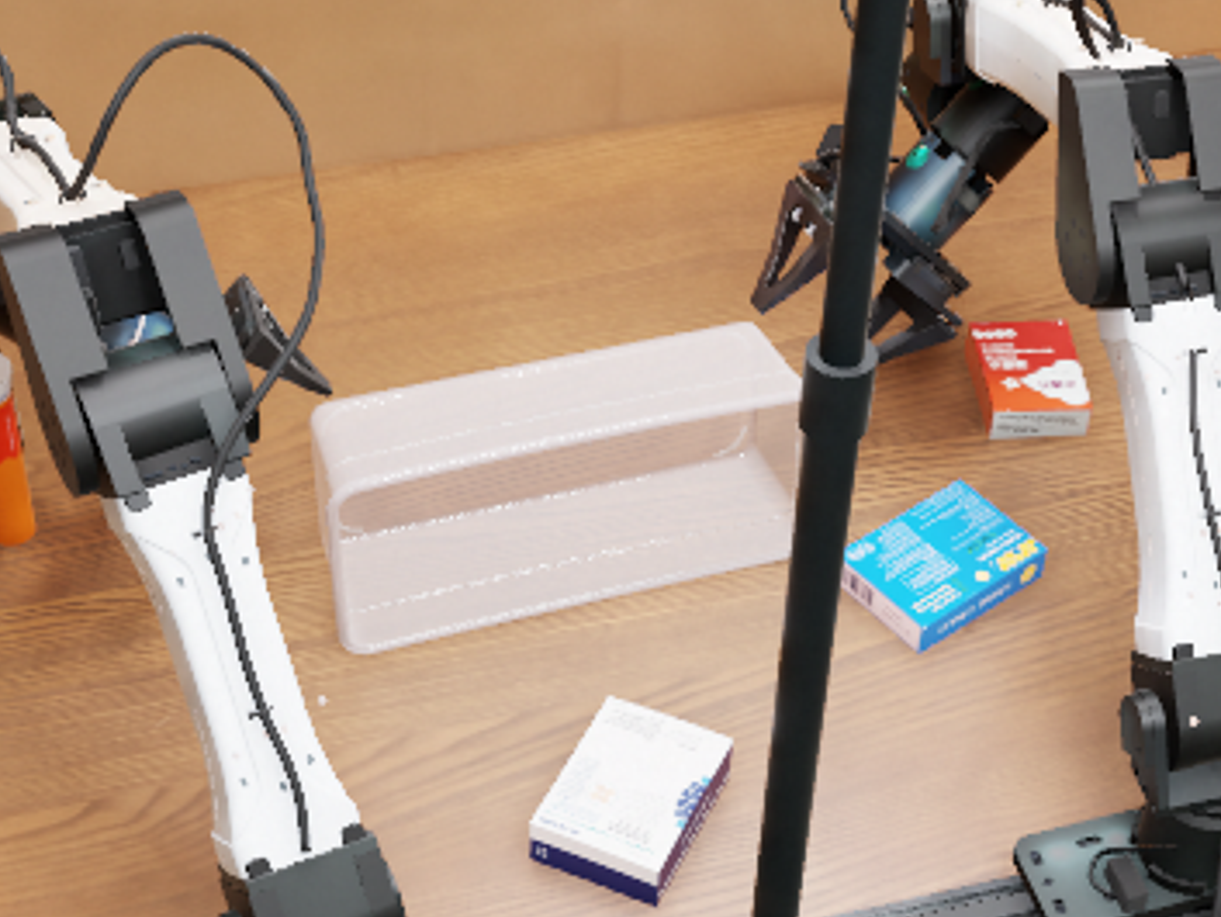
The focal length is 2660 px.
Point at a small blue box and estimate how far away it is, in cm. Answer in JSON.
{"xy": [959, 545], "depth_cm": 171.9}
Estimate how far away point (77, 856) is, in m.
1.501
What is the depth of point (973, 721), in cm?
165.3
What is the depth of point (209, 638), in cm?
126.9
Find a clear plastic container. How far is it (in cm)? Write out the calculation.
Position in the image: (479, 500)
Edge pixels: (541, 360), (587, 601)
Size in the image = √((587 − 541)² + (601 − 360)²) = 245 px
True size ≈ 15.4 cm
Distance = focal length × true size ÷ size in the image = 2660 × 15.4 ÷ 245 = 167.2 cm
